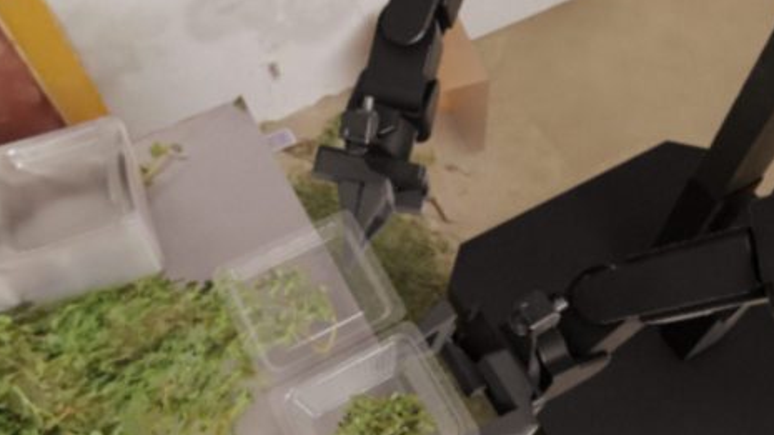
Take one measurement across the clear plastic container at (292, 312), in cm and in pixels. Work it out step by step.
Physical span ≈ 13.0 cm
Edge pixels: (236, 331), (378, 260)
Span in the image = sqrt((378 - 236)^2 + (331 - 260)^2) = 159 px
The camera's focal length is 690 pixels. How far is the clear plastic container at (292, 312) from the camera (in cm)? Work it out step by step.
Distance = focal length * physical span / span in the image = 690 * 13.0 / 159 = 56.4 cm
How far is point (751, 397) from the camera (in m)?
1.10
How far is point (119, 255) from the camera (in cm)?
58.7
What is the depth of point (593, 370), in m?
0.62
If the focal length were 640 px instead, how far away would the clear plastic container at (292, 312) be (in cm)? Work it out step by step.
Distance = focal length * physical span / span in the image = 640 * 13.0 / 159 = 52.3 cm
